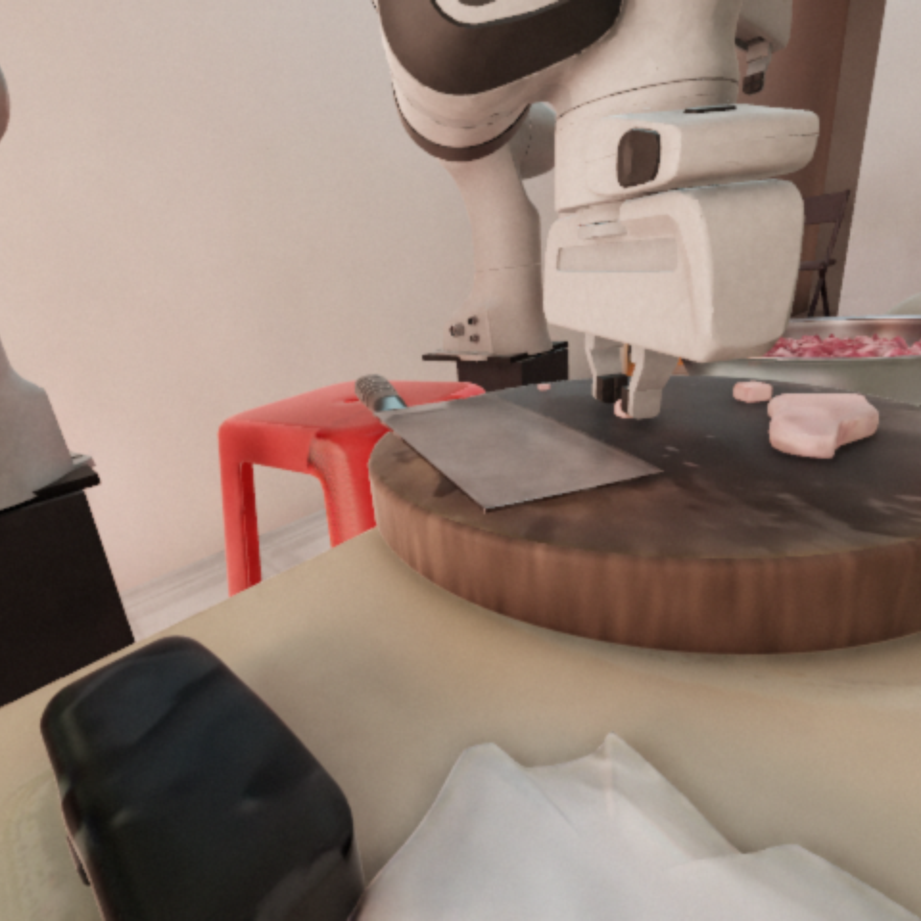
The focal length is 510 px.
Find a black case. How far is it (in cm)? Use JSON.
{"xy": [192, 833], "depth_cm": 11.1}
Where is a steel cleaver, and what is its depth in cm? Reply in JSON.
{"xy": [526, 444], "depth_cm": 29.7}
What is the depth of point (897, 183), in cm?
151.2
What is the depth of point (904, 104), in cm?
145.7
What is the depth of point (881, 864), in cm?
11.6
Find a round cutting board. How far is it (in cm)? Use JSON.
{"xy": [563, 563], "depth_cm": 18.7}
